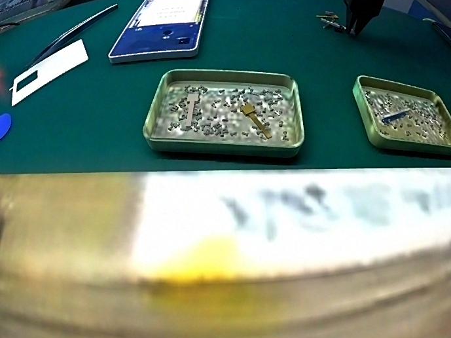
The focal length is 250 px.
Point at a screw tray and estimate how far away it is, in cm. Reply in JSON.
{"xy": [218, 120], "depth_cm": 15.1}
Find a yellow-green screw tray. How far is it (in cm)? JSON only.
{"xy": [432, 124], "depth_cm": 16.9}
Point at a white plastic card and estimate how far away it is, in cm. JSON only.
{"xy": [50, 69], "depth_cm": 17.9}
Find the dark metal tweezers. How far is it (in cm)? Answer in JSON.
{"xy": [40, 56], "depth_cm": 18.1}
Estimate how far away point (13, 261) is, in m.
0.07
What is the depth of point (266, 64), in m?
0.19
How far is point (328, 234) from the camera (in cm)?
8.3
